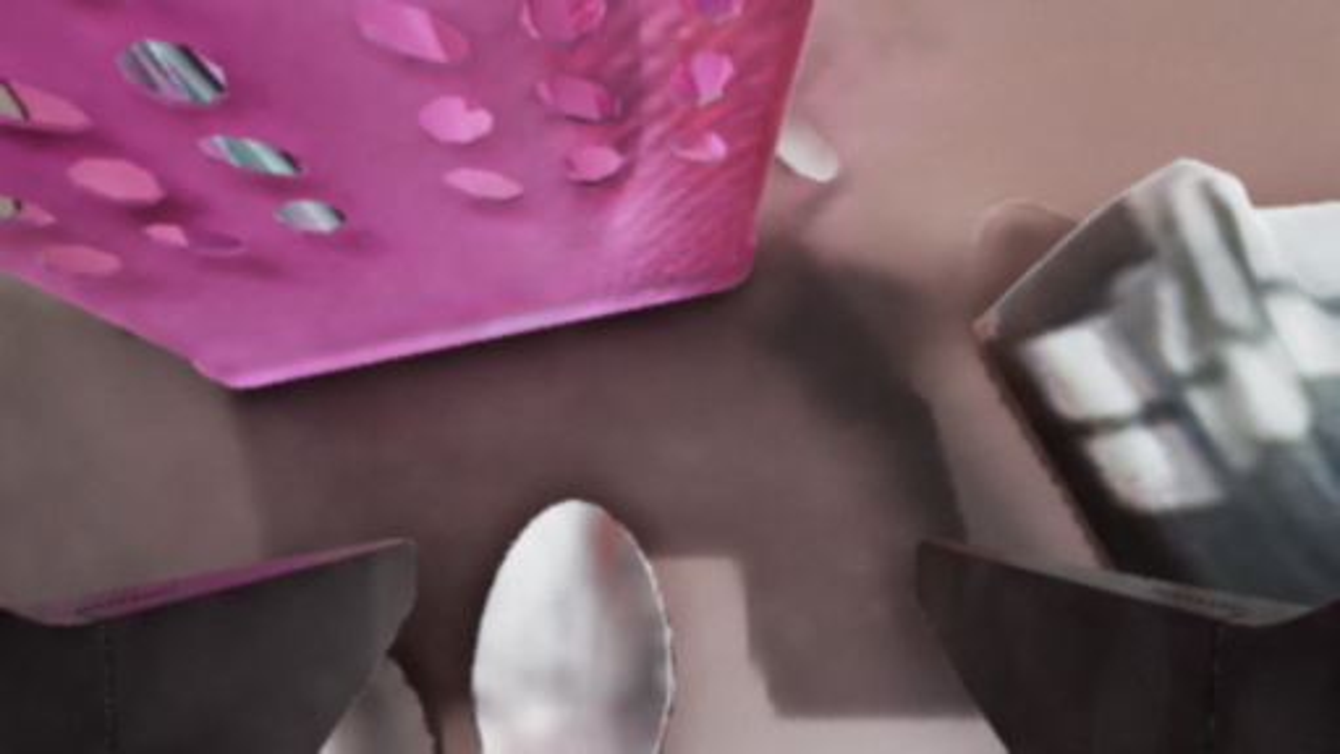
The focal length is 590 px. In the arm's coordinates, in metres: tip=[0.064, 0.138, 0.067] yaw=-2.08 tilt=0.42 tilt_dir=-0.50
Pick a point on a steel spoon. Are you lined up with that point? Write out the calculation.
Steel spoon: at (566, 619)
Where the gripper would land: (666, 578)
Gap right in the image ≈ -0.020 m
Gap up in the image ≈ -0.008 m
Image right, in the arm's axes = (cos(yaw), sin(yaw)) = (cos(-2.08), sin(-2.08)) = (-0.487, -0.873)
Image up, in the arm's axes = (-sin(yaw), cos(yaw)) = (0.873, -0.487)
Move = gap right × image right + gap up × image up = -0.020 × (-0.487, -0.873) + (-0.008) × (0.873, -0.487) = (0.003, 0.021) m
New position = tip + move = (0.064, 0.138) + (0.003, 0.021) = (0.067, 0.159) m
Length of the move = √(0.003² + 0.021²) = 0.021 m
Lined up (within 0.02 m)? 0.021 ≥ 0.02, so no
